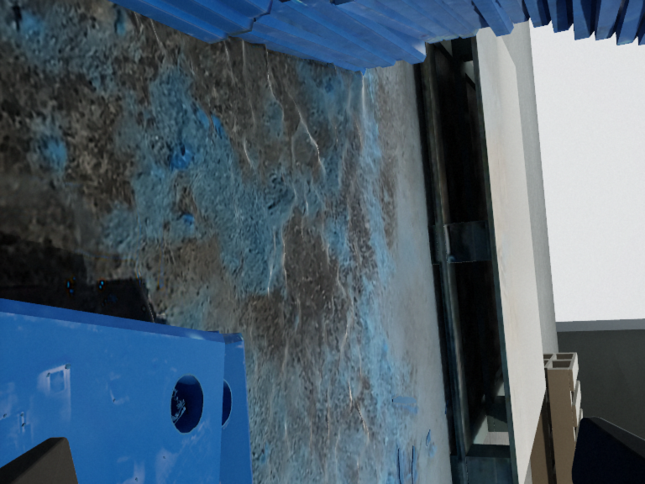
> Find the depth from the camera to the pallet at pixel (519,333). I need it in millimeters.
1873 mm from the camera.
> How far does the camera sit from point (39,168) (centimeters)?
Approximately 47.3 cm.
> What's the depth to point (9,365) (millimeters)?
It's about 303 mm away.
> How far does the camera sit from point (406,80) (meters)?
It's roughly 1.575 m from the lens.
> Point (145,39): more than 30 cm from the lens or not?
yes
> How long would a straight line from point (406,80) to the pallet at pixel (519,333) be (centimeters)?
I'd say 82.9 cm.
